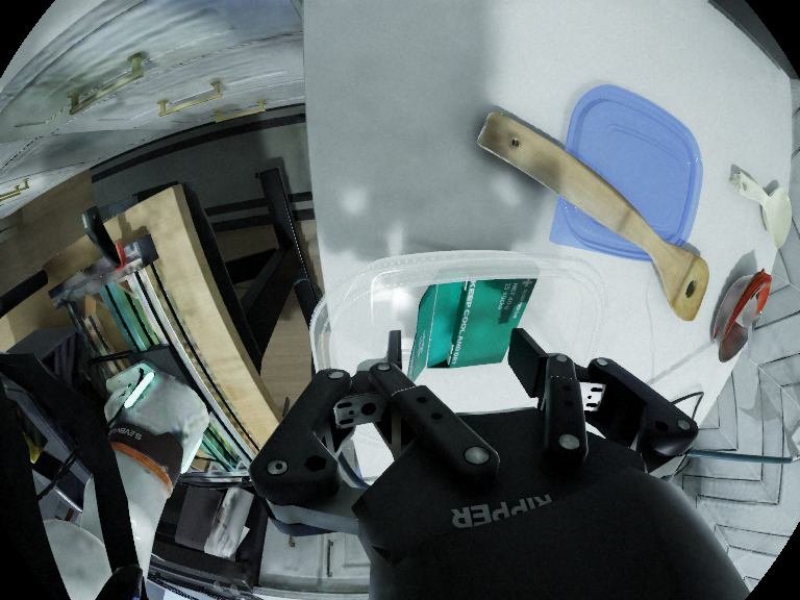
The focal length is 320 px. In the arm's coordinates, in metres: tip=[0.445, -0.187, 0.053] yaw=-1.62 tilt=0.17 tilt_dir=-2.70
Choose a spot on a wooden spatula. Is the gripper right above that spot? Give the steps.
Wooden spatula: at (534, 161)
Going straight down, the gripper lands at: (447, 322)
Gap right in the image ≈ 0.048 m
Gap up in the image ≈ 0.096 m
Image right, in the arm's axes = (cos(yaw), sin(yaw)) = (cos(-1.62), sin(-1.62)) = (-0.049, -0.999)
Image up, in the arm's axes = (-sin(yaw), cos(yaw)) = (0.999, -0.049)
Move = gap right × image right + gap up × image up = 0.048 × (-0.049, -0.999) + 0.096 × (0.999, -0.049) = (0.094, -0.053) m
Goal = tip + move = (0.445, -0.187) + (0.094, -0.053) = (0.539, -0.240) m
Distance to move = √(0.094² + (-0.053)²) = 0.108 m
Lined up (within 0.02 m)? 0.108 ≥ 0.02, so no
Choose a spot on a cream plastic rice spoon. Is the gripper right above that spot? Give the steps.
Cream plastic rice spoon: at (735, 181)
Going straight down, the gripper lands at: (447, 322)
Gap right in the image ≈ 0.309 m
Gap up in the image ≈ 0.125 m
Image right, in the arm's axes = (cos(yaw), sin(yaw)) = (cos(-1.62), sin(-1.62)) = (-0.049, -0.999)
Image up, in the arm's axes = (-sin(yaw), cos(yaw)) = (0.999, -0.049)
Move = gap right × image right + gap up × image up = 0.309 × (-0.049, -0.999) + 0.125 × (0.999, -0.049) = (0.110, -0.315) m
Goal = tip + move = (0.445, -0.187) + (0.110, -0.315) = (0.555, -0.502) m
Distance to move = √(0.110² + (-0.315)²) = 0.334 m
Lined up (within 0.02 m)? 0.334 ≥ 0.02, so no
